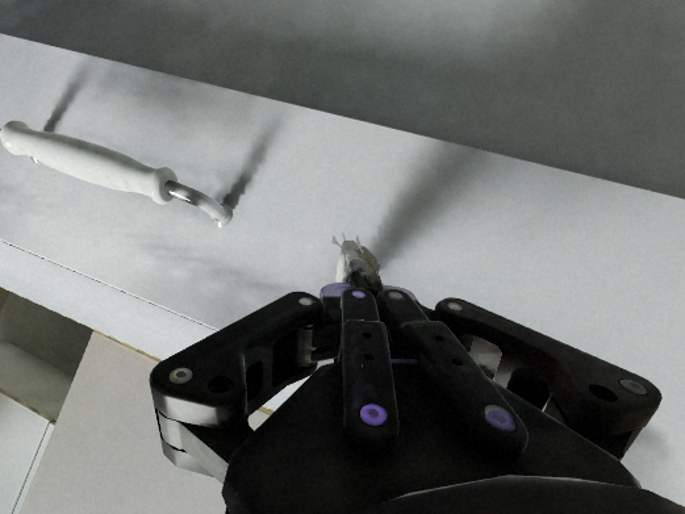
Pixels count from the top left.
In the photo, the surface at 201,220 is found to the left of the gripper.
The alignment correction needed for the surface at 304,20 in the gripper frame is 0.017 m to the left and 0.108 m up.
Laterally, the surface at 399,155 lies away from the gripper tips by 0.026 m to the right.
The distance between the lens and the surface at 399,155 is 0.187 m.
The gripper's remaining advance to be level with the surface at 304,20 is 0.142 m.
Along the gripper's pointing direction, the surface at 201,220 lies ahead of the fingertips by 0.035 m.
In the gripper's frame, the surface at 399,155 sits relative to its pointing line, up or down, at 0.042 m up.
